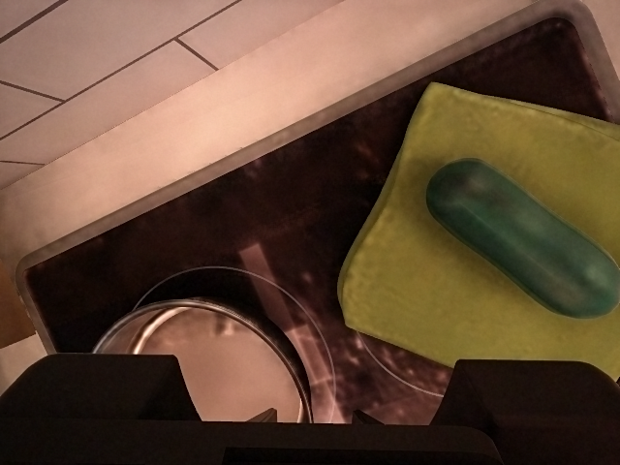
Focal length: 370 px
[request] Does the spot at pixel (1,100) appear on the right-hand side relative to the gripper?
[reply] Nope
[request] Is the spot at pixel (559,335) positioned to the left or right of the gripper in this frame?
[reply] Right
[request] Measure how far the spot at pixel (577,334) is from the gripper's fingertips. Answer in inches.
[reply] 4.2 inches
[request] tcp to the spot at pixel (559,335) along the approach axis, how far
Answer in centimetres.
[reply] 0.8 centimetres
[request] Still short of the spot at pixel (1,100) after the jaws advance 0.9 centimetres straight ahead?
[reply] Yep
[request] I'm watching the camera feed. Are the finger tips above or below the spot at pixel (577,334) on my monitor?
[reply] Below
